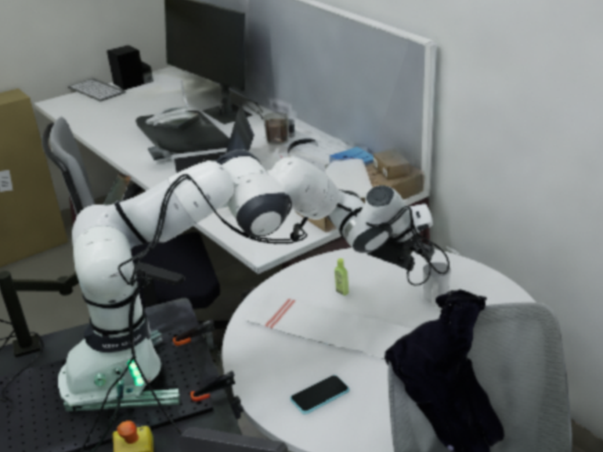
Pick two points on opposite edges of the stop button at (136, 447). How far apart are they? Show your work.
Real span: about 8.1 cm
Edge pixels: (113, 447), (154, 447)
Span in the image = 154 - 113 = 41 px
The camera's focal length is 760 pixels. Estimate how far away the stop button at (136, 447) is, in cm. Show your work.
Depth = focal length * real span / span in the image = 760 * 8.1 / 41 = 150.1 cm
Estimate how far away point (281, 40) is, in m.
3.17
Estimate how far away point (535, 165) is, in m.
2.39
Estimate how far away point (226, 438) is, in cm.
119.4
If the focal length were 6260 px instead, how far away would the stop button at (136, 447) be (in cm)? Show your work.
Depth = focal length * real span / span in the image = 6260 * 8.1 / 41 = 1236.7 cm
